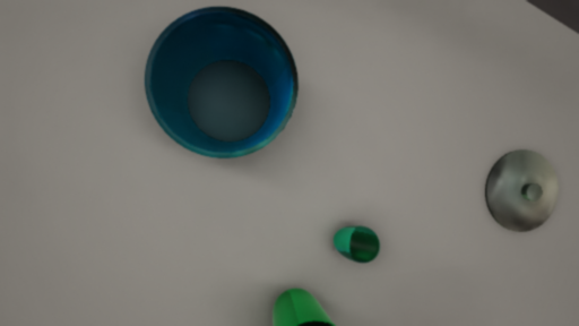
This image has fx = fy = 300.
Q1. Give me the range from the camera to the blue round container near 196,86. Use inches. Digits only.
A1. 11.1

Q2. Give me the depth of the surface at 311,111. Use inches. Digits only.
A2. 11.9

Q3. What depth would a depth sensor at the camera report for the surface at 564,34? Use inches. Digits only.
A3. 13.4

